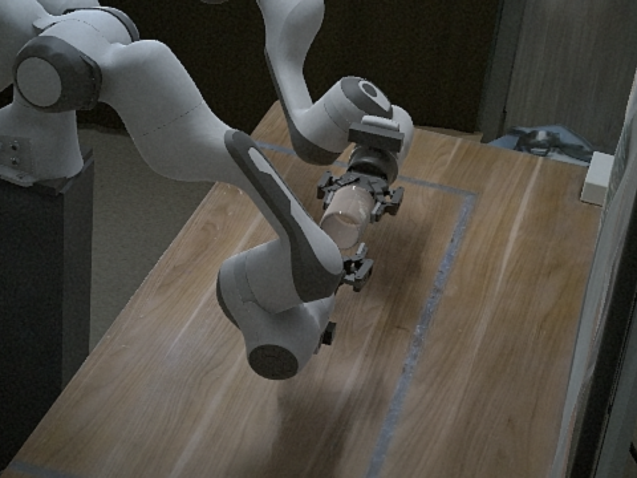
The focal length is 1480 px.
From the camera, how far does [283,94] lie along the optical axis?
2.64 meters

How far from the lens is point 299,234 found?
1.97 meters

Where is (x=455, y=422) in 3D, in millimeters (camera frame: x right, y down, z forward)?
(208, 279, 2243)

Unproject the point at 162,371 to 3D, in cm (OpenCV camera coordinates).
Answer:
(-24.0, 20.3, 227.7)

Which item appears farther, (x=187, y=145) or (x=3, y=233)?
(x=3, y=233)

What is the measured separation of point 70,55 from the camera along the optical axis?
75.64 inches

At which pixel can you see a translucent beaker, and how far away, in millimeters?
[357, 205], 2339 millimeters

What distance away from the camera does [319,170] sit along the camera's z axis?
2.86m

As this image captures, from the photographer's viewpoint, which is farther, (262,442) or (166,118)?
(262,442)

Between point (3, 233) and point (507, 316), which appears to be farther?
point (3, 233)

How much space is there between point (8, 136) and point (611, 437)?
1.47 m

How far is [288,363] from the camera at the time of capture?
6.608ft

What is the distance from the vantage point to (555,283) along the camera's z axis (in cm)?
260.6

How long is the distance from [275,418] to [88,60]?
619mm

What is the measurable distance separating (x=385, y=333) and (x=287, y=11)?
613 mm

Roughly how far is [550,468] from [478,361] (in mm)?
263

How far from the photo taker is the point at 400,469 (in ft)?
7.01

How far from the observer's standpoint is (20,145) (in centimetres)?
267.5
